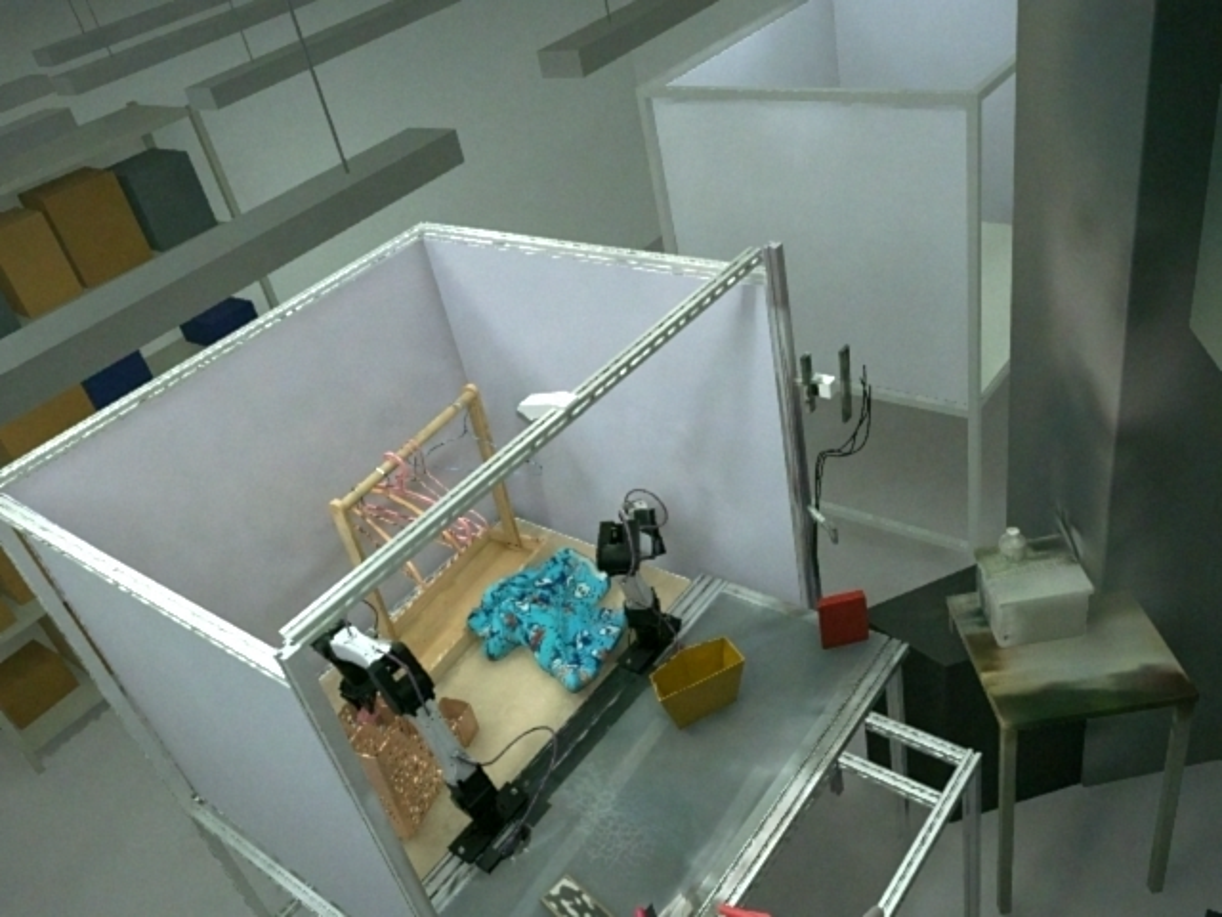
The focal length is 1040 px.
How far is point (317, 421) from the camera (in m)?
2.671
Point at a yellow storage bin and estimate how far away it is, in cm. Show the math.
Location: (692, 688)
Endpoints: (659, 700), (744, 658)
Size in pixels = √((744 − 659)² + (700 − 658)²) = 95 px
True size ≈ 22.1 cm
Depth = focal length × true size ÷ size in pixels = 1040 × 22.1 ÷ 95 = 241.9 cm
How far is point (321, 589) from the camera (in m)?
2.803
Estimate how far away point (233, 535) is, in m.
2.553
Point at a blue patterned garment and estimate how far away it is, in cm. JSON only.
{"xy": [562, 585], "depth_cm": 288.1}
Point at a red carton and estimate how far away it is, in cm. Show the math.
Location: (850, 625)
Endpoints: (819, 622), (866, 616)
Size in pixels = √((866 − 819)² + (622 − 616)²) = 47 px
True size ≈ 11.6 cm
Depth = focal length × true size ÷ size in pixels = 1040 × 11.6 ÷ 47 = 256.7 cm
